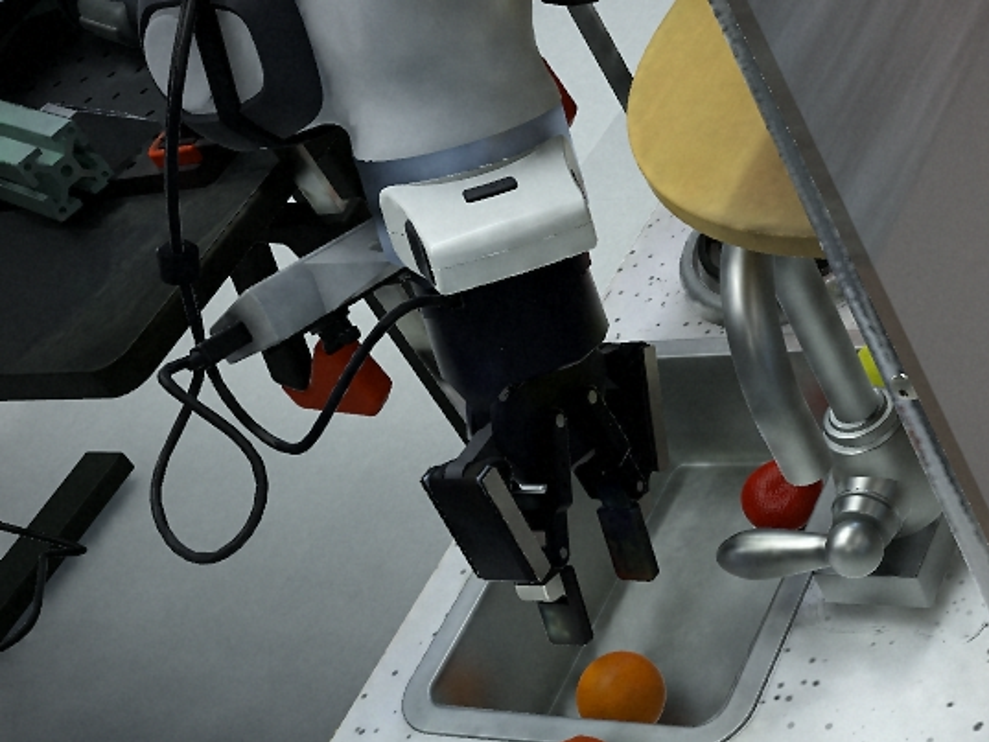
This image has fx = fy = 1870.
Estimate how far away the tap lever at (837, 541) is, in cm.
79.8
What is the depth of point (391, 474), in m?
2.036
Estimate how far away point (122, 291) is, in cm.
94.6
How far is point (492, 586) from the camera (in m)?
0.895
